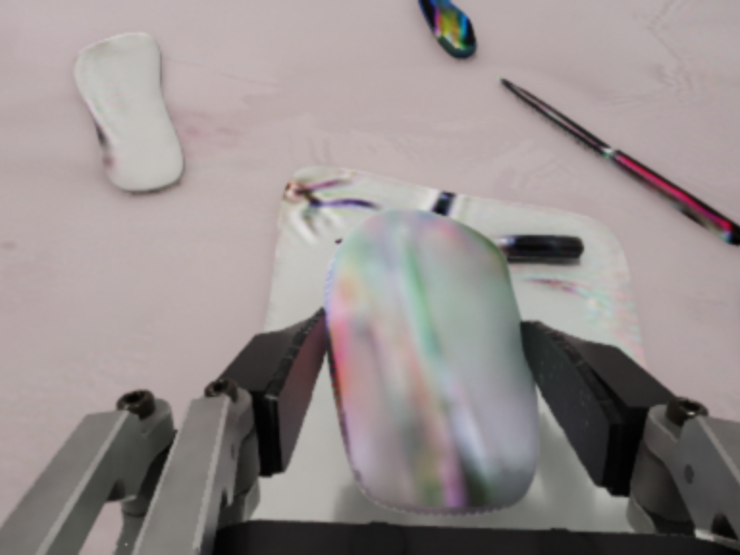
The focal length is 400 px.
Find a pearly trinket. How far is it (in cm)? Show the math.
Location: (475, 411)
Opposite edges: (398, 208), (459, 516)
Size in pixels = √((459 − 398)² + (516 − 208)²) = 314 px
Physical size ≈ 9.4 cm
Distance from the camera = focal length × physical size ÷ size in pixels = 400 × 9.4 ÷ 314 = 12.0 cm
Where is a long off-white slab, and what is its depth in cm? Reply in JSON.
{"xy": [118, 87], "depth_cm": 27.6}
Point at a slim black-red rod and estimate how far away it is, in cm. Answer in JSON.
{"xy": [646, 180], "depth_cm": 26.6}
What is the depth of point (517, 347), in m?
0.12
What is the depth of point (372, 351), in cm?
11.7
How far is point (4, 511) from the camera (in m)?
0.15
